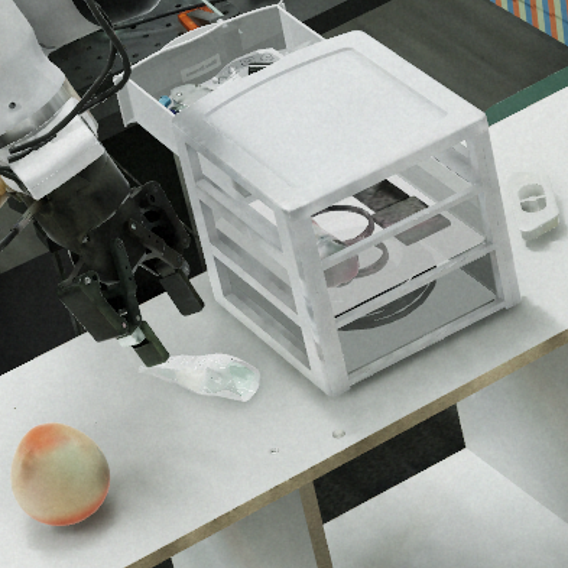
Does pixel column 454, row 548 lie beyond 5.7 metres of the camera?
no

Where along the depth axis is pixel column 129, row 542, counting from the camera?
2.44 metres

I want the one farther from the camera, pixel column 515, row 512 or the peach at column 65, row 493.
pixel column 515, row 512

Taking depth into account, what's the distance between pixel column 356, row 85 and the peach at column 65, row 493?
0.41 metres

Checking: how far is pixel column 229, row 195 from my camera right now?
2.59 metres

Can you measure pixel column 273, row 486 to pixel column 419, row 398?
0.14 metres

